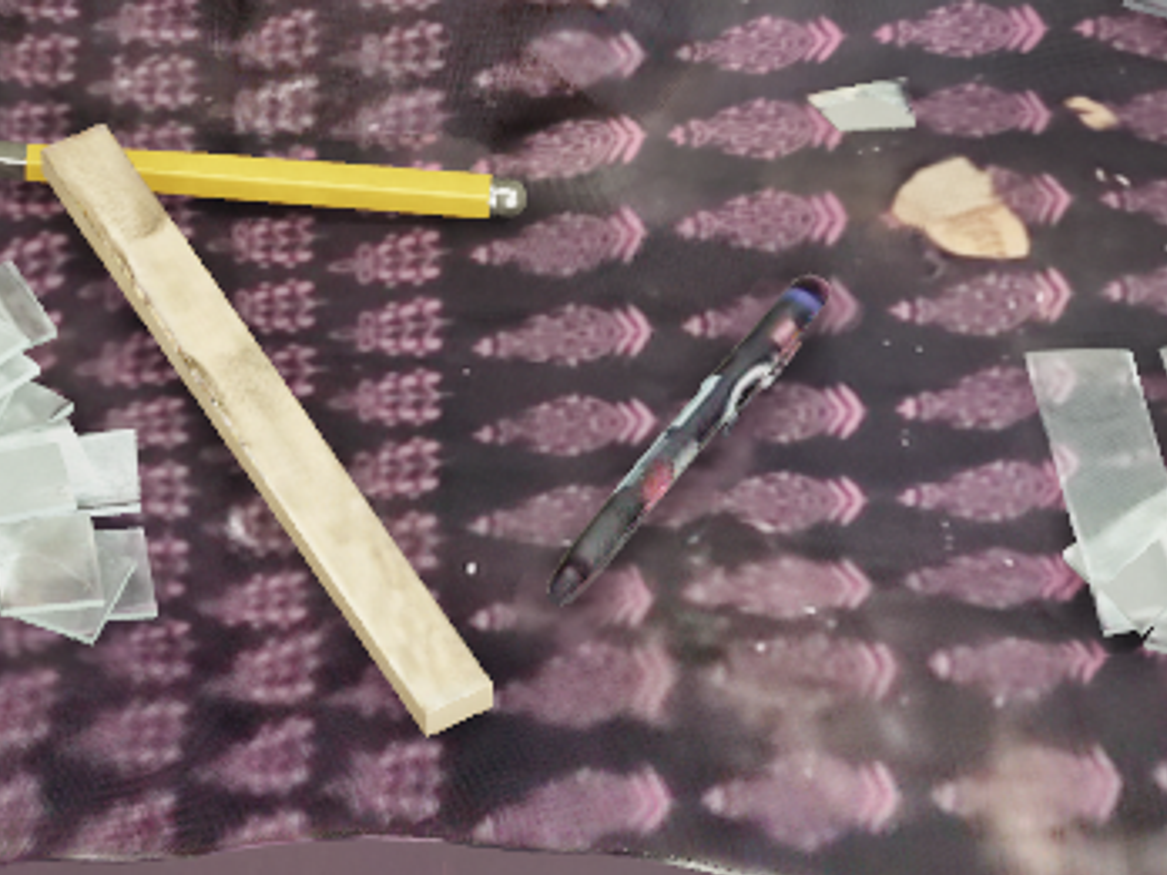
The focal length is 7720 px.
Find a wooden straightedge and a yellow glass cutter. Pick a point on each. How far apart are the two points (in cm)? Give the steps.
Wooden straightedge: pixel (253, 420), depth: about 200.2 cm
Yellow glass cutter: pixel (246, 179), depth: about 206.5 cm
Offset in the image plane: about 6.6 cm
Depth offset = 206.5 - 200.2 = 6.3 cm
Straight-line distance = sqrt(offset in the image plane^2 + depth offset^2) = sqrt(6.6^2 + 6.3^2) = 9.1 cm
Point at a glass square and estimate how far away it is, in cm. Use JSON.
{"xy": [21, 551], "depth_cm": 197.5}
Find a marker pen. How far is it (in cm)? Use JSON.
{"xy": [752, 360], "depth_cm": 203.5}
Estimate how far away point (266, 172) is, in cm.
206.7
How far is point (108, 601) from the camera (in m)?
1.971
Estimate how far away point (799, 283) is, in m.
2.059
